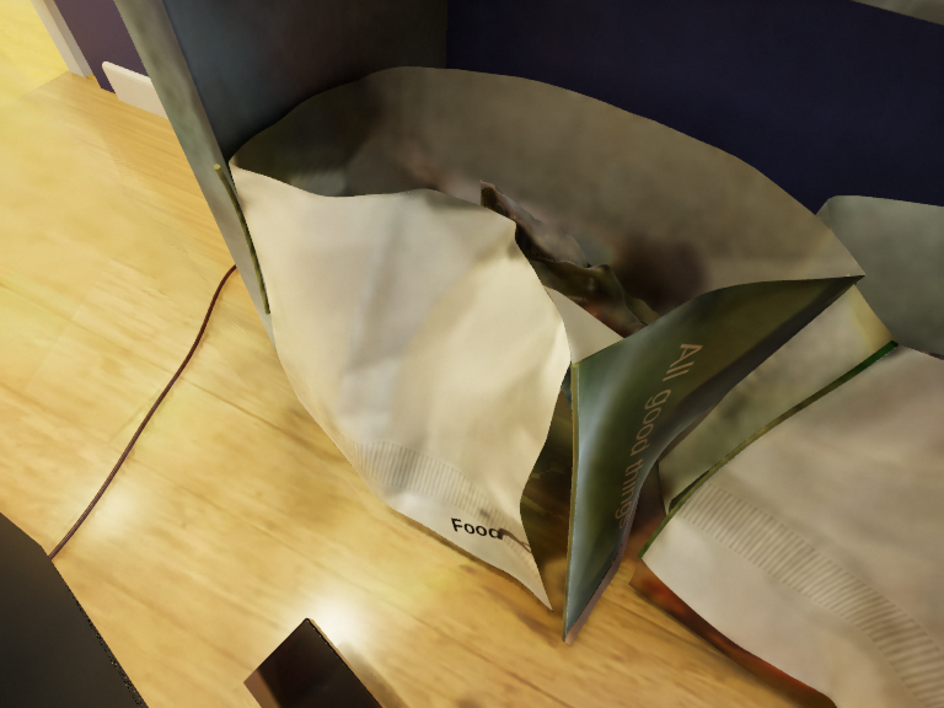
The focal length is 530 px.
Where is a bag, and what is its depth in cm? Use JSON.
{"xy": [475, 250], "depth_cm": 50.9}
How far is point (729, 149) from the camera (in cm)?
72.4
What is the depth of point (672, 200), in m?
0.62
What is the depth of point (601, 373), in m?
0.40
